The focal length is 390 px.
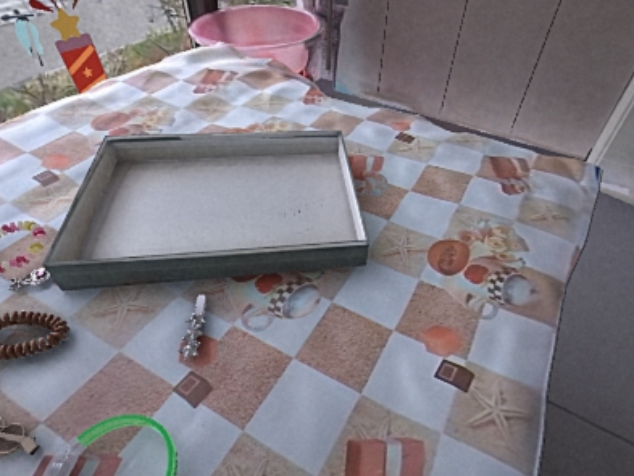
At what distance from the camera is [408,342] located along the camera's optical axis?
343mm

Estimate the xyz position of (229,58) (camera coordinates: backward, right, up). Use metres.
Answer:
(-0.834, -0.176, 0.367)

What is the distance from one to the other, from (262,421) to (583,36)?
1.581 metres

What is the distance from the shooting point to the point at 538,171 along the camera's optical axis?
20.97 inches

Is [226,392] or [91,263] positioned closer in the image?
[226,392]

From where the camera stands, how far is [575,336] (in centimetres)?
93.4

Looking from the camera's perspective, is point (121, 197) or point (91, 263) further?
point (121, 197)

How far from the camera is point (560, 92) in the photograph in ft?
4.633

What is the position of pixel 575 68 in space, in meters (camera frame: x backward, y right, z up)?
(-1.346, 0.910, 0.593)

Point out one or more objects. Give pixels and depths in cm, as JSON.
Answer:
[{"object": "brown coil hair tie", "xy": [57, 328], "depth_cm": 34.4}, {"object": "grey green tray", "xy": [266, 208], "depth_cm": 47.2}]

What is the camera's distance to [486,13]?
4.580 ft

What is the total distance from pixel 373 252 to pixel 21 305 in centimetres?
33.7

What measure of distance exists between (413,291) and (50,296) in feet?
1.129

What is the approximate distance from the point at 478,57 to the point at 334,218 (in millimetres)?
1369

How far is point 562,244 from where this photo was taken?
1.403 ft

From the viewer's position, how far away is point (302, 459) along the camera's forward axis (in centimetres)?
27.8

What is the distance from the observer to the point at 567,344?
918mm

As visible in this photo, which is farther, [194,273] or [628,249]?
[628,249]
